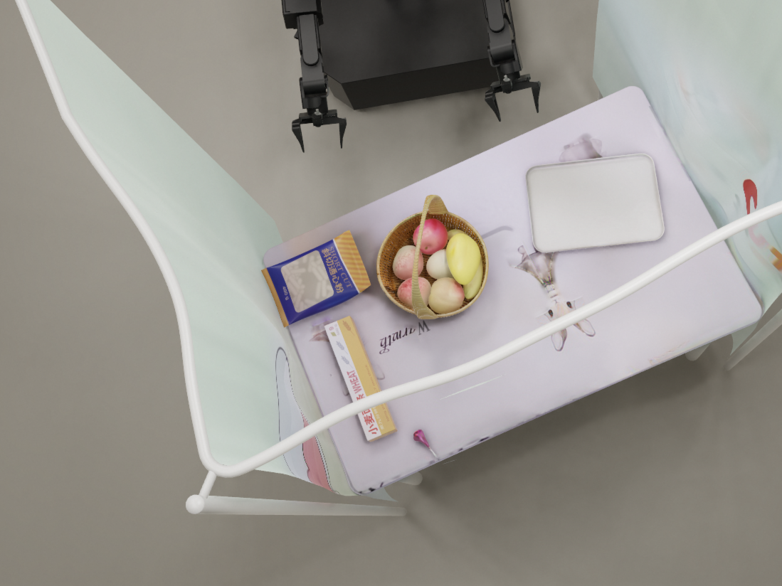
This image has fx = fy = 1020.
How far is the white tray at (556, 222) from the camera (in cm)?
234.1
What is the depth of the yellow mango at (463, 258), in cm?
234.0
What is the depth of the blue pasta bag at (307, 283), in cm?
240.1
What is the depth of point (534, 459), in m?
2.96
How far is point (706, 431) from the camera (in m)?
2.92
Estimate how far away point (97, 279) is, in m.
3.28
